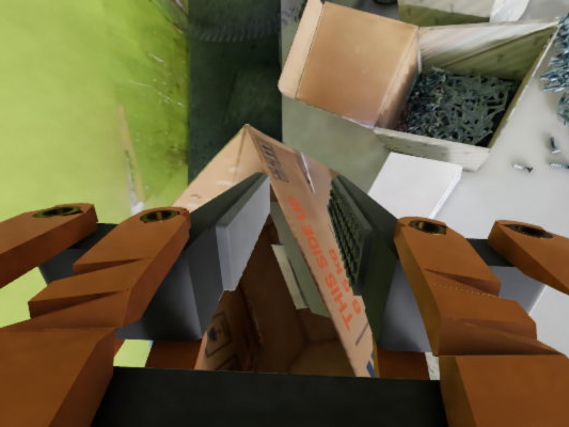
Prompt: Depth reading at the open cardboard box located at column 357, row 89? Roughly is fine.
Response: It's 26 cm away.

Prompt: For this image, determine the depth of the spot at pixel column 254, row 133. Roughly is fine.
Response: Estimated at 20 cm.

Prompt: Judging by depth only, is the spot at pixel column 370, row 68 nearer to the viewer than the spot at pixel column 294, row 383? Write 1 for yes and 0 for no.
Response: 0

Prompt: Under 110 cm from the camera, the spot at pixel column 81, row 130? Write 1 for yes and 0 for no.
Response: 1

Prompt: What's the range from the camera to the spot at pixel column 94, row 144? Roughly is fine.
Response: Depth: 57 cm.

